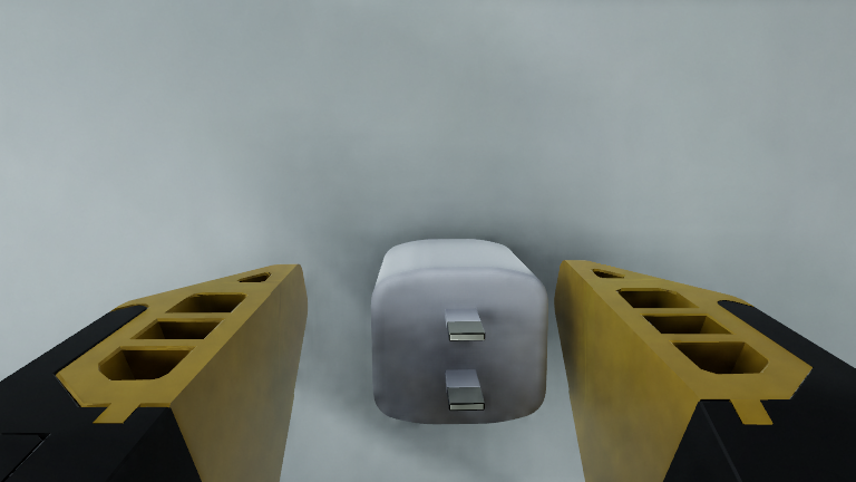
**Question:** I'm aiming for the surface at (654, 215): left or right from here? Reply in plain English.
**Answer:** The side of the gripper that the surface at (654, 215) is on is the right.

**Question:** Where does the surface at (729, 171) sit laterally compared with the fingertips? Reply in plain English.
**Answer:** The left-right offset of the surface at (729, 171) with respect to the end effector is 8.0 cm to the right.

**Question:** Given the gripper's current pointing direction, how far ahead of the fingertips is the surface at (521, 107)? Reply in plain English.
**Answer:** Along where the gripper points, the separation between its tips and the surface at (521, 107) is 4.2 cm.

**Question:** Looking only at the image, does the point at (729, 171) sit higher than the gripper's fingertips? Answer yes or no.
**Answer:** Yes.

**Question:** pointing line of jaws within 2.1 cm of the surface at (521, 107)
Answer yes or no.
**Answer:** No.

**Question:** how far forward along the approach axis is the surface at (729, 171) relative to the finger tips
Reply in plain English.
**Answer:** Counting only the direction the gripper points, the surface at (729, 171) is ahead of the jaw tips by 3.5 cm.

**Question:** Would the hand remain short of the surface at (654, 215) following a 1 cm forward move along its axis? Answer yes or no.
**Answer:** Yes.

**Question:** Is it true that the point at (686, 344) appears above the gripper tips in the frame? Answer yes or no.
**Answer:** No.

